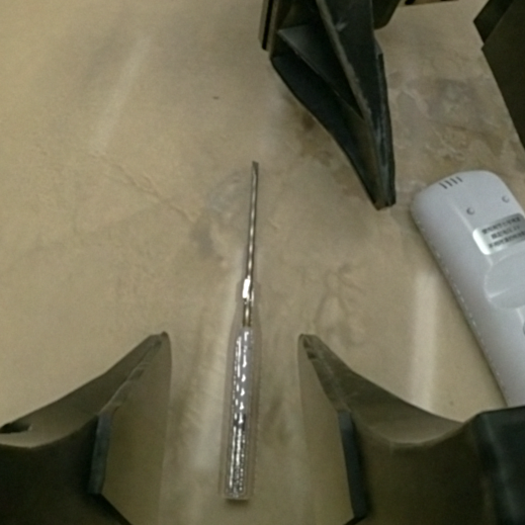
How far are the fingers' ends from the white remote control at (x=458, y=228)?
10.0cm.
